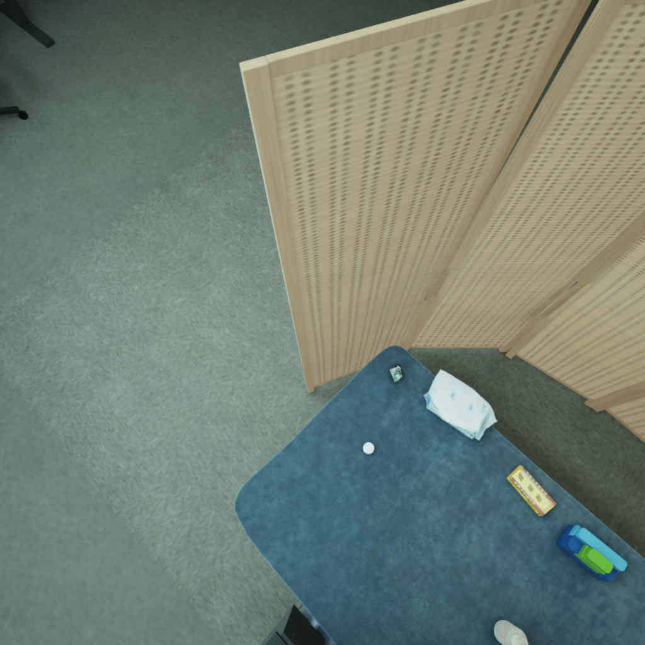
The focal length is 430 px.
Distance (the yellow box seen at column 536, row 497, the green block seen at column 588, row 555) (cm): 17
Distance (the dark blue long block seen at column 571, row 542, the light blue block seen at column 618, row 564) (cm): 11
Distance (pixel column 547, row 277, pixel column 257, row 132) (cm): 115
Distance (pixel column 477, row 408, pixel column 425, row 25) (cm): 98
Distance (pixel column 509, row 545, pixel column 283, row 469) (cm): 65
